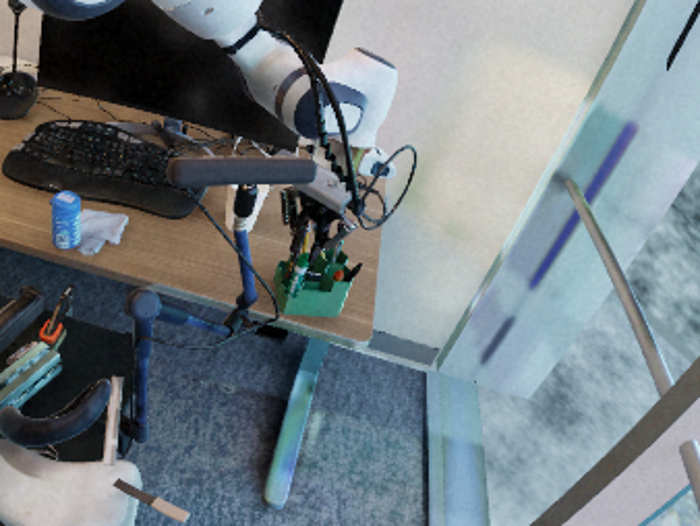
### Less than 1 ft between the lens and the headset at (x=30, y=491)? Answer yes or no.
No.

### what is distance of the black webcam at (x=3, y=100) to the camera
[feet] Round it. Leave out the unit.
4

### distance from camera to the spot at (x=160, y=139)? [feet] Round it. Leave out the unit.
5

